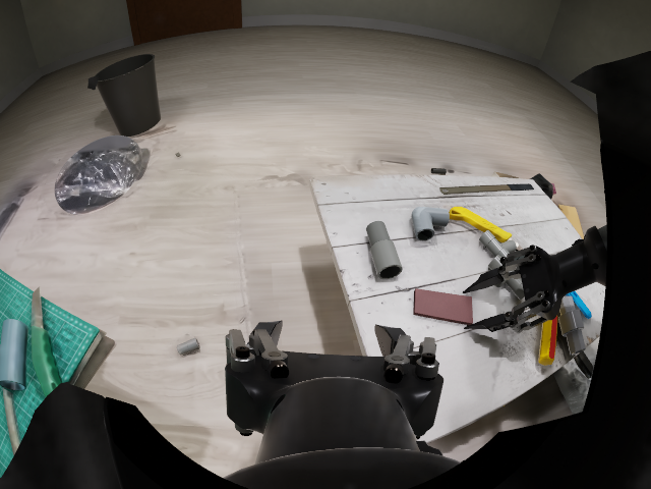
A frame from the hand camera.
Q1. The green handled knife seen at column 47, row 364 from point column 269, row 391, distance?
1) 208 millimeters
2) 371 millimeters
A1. 2

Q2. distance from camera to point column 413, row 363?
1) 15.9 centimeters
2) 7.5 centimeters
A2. 1

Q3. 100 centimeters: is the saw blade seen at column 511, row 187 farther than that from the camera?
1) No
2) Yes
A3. 1

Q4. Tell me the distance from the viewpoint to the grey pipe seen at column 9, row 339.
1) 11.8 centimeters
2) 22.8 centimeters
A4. 2

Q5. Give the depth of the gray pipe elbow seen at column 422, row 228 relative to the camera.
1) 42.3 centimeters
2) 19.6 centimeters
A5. 1

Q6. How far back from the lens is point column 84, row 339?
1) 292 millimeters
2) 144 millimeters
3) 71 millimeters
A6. 1

